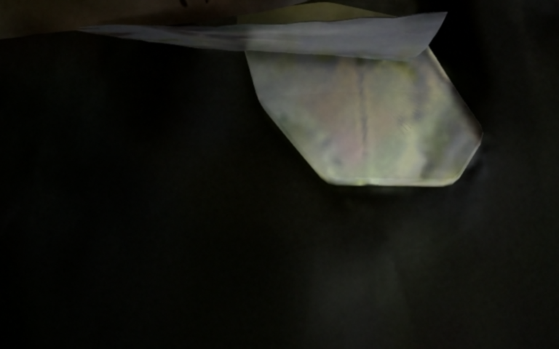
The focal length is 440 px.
Q1. Say how far the point at column 546, row 216 is from the point at column 165, row 200. (Unit: inches)
A1. approx. 6.7in

Q2. Please report the distance between the lens and the point at column 165, row 200. (Unit: inches)
A2. approx. 8.5in

Q3. What is the Euclidean distance between the point at column 435, row 83 and the point at column 87, row 292 (inches)?
A3. approx. 7.4in

Q4. Say how much deeper the point at column 123, row 65 sits than the point at column 435, row 83. (Unit: inches)
A4. approx. 1.9in

Q5. Estimate depth: the point at column 321, row 150. (Unit: inches)
A5. approx. 7.8in

Q6. Could you estimate how far the point at column 140, row 237 is from the camera (inches)?
A6. approx. 8.3in

Q7. Quick one: depth of the point at column 546, row 216 (inches)?
A7. approx. 7.3in

Q8. Find the depth of the point at column 87, row 292. (Unit: inches)
A8. approx. 8.1in

